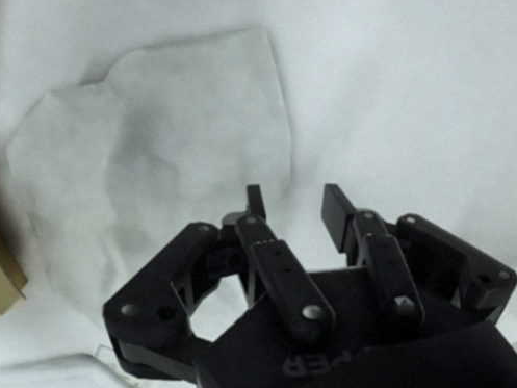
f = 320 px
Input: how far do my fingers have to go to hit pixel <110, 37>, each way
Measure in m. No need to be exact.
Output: left 0.10, up 0.09, forward 0.02
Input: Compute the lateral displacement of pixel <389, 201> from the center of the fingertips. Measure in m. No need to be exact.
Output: right 0.08
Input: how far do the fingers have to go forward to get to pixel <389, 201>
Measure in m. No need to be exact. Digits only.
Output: 0.03
